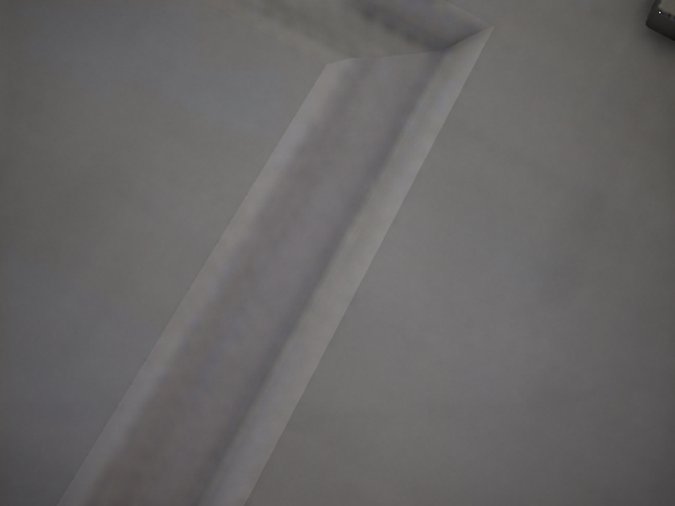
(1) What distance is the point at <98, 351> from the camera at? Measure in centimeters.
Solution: 27.9
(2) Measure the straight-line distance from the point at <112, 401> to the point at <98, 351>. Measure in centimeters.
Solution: 1.9
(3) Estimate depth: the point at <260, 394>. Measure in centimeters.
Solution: 29.0
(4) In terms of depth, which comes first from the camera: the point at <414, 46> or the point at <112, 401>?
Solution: point at <112, 401>
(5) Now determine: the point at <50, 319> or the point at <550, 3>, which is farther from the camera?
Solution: point at <550, 3>
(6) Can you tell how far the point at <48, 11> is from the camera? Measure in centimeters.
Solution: 32.2
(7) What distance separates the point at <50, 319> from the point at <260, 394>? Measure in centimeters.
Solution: 8.1
